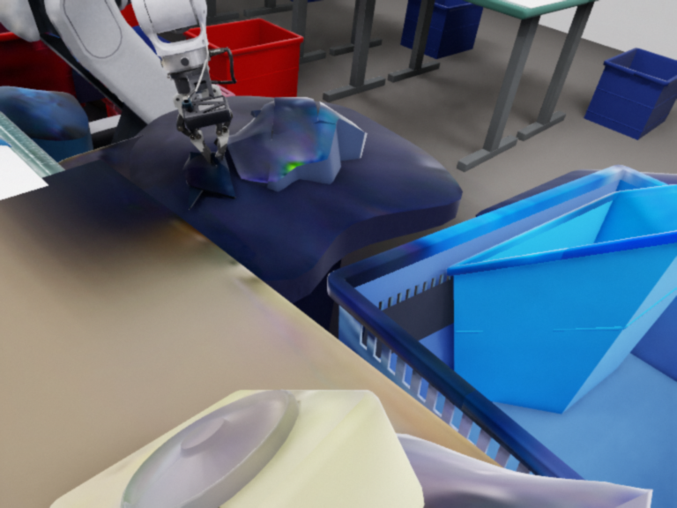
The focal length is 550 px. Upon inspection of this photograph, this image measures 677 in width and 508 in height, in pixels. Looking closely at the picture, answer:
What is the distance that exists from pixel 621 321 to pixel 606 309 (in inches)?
1.46

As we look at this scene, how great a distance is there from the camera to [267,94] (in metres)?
2.643

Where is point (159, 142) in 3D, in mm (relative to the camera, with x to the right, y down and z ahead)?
(-362, -225, 1114)

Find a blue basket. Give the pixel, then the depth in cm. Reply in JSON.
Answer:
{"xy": [572, 332], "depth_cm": 81.7}

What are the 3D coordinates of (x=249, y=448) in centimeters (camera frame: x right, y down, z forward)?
(-4.6, 10.0, 28.4)

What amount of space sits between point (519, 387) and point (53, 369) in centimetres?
70.8

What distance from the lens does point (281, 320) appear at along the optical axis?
61.2 centimetres

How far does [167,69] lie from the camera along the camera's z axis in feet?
2.838

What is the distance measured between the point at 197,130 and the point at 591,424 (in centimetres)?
83.6

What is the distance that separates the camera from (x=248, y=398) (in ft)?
1.199

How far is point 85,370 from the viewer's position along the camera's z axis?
0.531m

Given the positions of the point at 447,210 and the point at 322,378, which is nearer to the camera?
the point at 322,378

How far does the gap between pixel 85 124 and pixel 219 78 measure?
1176mm

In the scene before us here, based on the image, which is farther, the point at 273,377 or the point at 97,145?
the point at 97,145

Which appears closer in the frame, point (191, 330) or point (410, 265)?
point (191, 330)

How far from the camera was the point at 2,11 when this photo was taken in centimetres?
111.7

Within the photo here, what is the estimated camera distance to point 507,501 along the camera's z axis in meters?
0.332

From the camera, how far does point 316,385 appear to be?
21.55 inches
